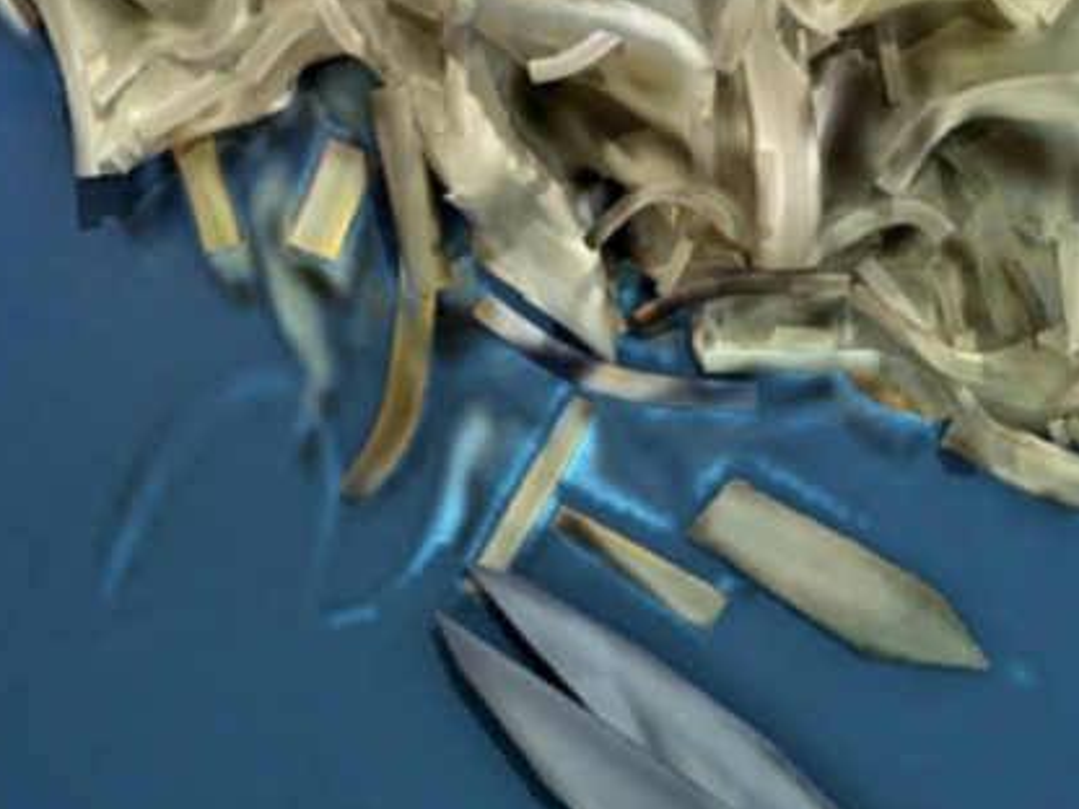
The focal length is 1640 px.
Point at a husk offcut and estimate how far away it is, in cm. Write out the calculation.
Location: (906, 623)
Endpoints: (708, 505), (979, 668)
Size in pixels = √((979 − 708)² + (668 − 505)²) = 316 px
Physical size ≈ 5.2 cm
Depth = focal length × physical size / size in pixels = 1640 × 5.2 / 316 = 27.0 cm
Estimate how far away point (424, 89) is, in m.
0.268
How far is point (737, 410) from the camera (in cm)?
27.9
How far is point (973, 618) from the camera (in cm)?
27.3
